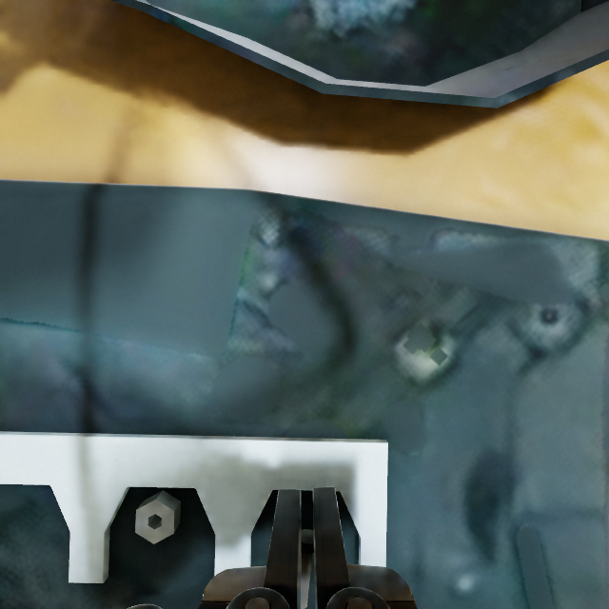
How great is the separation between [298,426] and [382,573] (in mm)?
55

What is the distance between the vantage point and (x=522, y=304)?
0.409 ft

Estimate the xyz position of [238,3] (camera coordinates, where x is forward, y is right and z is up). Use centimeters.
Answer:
(13.4, -2.5, 11.6)

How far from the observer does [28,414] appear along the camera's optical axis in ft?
0.41

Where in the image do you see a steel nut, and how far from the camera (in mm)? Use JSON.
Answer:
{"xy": [155, 527], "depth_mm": 118}

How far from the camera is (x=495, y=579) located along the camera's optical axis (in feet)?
0.40

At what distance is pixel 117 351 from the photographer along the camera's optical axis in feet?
0.41

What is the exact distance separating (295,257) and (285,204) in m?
0.02

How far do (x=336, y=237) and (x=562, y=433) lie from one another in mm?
107

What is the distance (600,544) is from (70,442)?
0.19m

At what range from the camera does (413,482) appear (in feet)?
0.41

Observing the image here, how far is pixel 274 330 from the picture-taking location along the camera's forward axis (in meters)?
0.12

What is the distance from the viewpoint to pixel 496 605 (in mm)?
123

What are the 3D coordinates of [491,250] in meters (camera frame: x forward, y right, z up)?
(0.125, 0.068, 0.019)

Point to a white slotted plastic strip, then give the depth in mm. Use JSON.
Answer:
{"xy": [75, 463], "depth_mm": 119}

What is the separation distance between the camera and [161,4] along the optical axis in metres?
0.13
